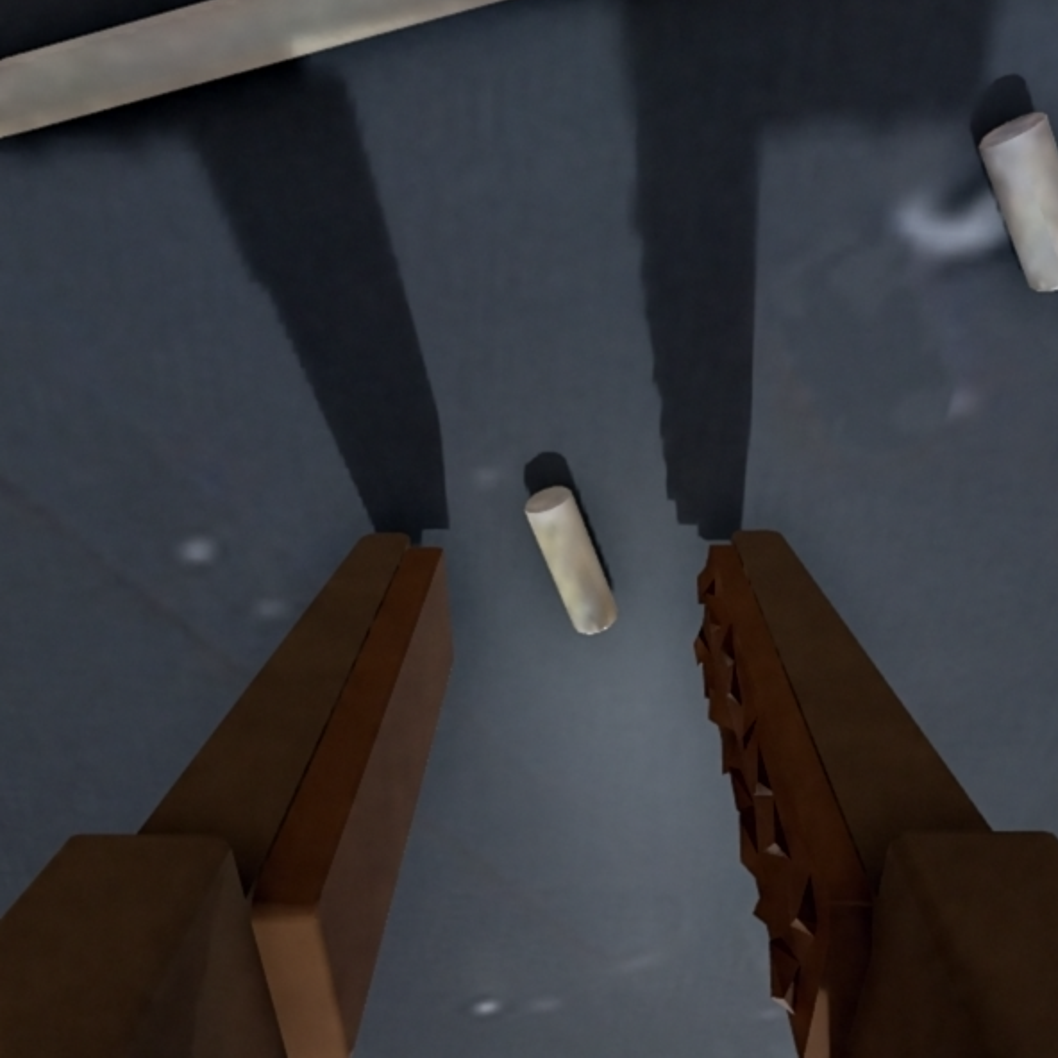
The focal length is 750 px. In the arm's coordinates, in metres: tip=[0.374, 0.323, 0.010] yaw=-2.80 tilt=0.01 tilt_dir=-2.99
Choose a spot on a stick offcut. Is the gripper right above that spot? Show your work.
Stick offcut: pixel (565, 551)
Spot straight below the gripper: (571, 572)
Gap right in the picture ≈ 0.000 m
Gap up in the picture ≈ 0.002 m
Picture right, in the arm's axes = (cos(yaw), sin(yaw)) = (cos(-2.80), sin(-2.80)) = (-0.942, -0.335)
Picture up, in the arm's axes = (-sin(yaw), cos(yaw)) = (0.335, -0.942)
Move = gap right * picture right + gap up * picture up = 0.000 * (-0.942, -0.335) + 0.002 * (0.335, -0.942) = (0.001, -0.002) m
Target = tip + move = (0.374, 0.323) + (0.001, -0.002) = (0.375, 0.321) m
Distance to move = sqrt(0.001^2 + (-0.002)^2) = 0.002 m
Lined up (within 0.02 m)? 0.002 < 0.02, so yes
